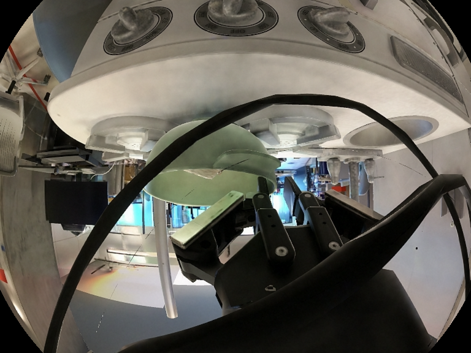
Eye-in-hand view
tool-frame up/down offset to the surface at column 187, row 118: Up 2.4 inches
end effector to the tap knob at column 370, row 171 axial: 5.5 inches
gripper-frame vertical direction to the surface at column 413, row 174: Down
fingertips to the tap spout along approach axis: 5.6 inches
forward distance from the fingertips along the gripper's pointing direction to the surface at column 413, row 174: 3.2 inches
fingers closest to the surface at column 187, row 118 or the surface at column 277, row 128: The surface at column 277, row 128
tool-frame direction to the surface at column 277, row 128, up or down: Up
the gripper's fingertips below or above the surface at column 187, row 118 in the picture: Below
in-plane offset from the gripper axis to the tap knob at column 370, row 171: Right 9.4 inches and down 1.3 inches
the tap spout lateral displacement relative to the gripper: Right 7.4 inches
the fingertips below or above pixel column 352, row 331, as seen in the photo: Above
